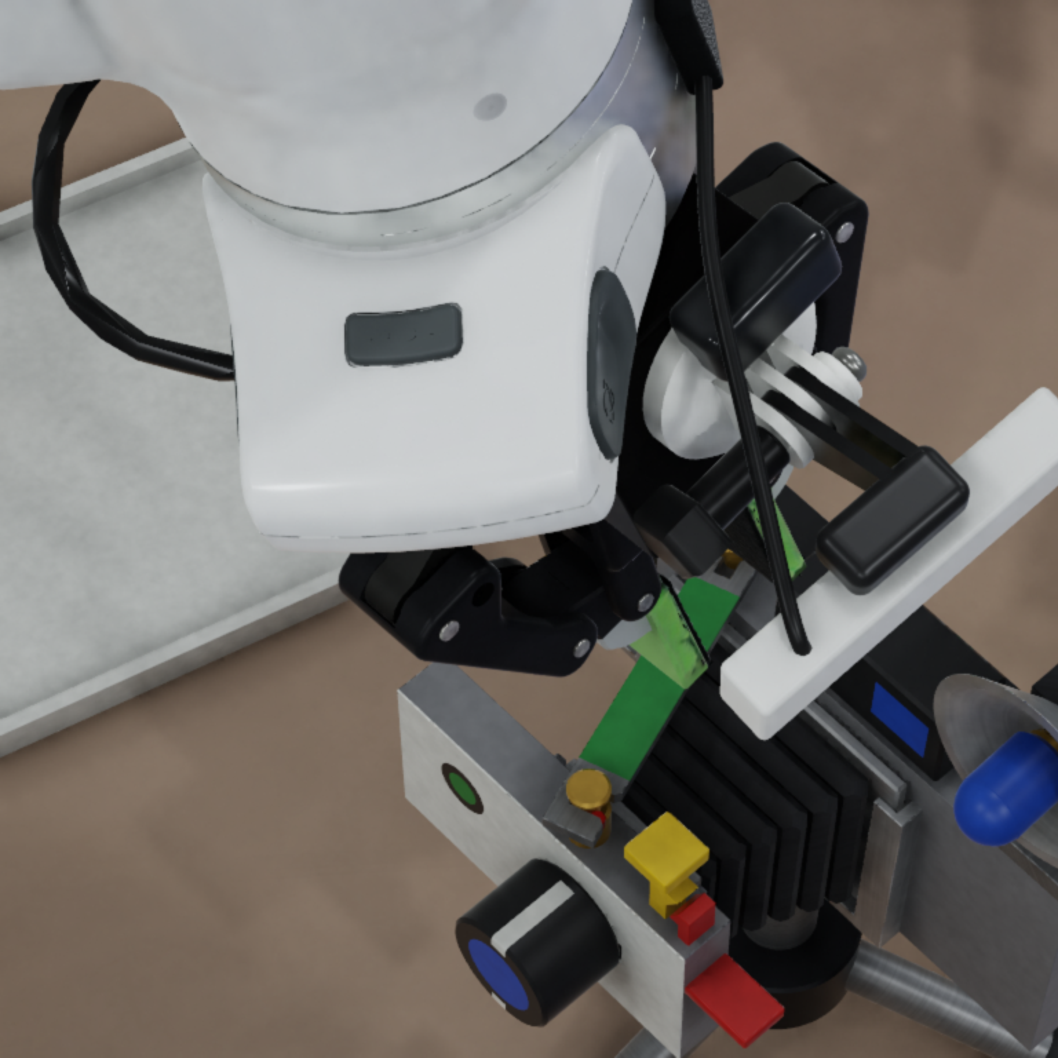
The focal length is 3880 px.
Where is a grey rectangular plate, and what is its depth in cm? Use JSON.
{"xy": [626, 876], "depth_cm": 94.4}
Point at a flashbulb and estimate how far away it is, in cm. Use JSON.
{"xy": [996, 805], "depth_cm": 87.2}
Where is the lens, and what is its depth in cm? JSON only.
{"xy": [547, 952], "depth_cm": 94.6}
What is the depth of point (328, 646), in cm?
118.7
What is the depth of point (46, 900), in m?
1.133
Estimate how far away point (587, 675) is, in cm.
118.5
